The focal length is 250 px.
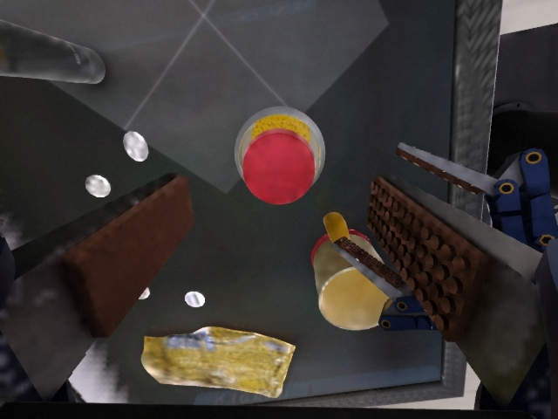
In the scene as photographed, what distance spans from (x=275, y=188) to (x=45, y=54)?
0.754 ft

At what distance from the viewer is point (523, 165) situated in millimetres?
129

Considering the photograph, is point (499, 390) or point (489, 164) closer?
point (499, 390)

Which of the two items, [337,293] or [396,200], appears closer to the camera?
[396,200]

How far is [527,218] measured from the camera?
0.480 feet

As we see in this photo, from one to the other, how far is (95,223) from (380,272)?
173mm

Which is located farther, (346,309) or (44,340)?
(346,309)

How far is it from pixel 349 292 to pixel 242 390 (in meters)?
0.303

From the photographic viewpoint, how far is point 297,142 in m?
0.118

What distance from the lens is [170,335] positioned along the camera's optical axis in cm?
40.6

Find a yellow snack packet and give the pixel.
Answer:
(220,360)

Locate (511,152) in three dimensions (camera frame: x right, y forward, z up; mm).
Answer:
(484, 512, 119)

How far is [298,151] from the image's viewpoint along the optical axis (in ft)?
0.393

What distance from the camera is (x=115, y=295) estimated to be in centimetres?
5.2

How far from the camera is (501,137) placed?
1.771ft

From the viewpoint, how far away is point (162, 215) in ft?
0.238

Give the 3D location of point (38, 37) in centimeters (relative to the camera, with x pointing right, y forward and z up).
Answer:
(-19.2, 19.7, 13.7)

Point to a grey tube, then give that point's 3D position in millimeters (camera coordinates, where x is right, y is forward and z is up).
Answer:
(23, 42), at (-191, 184, 124)

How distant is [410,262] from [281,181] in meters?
0.076
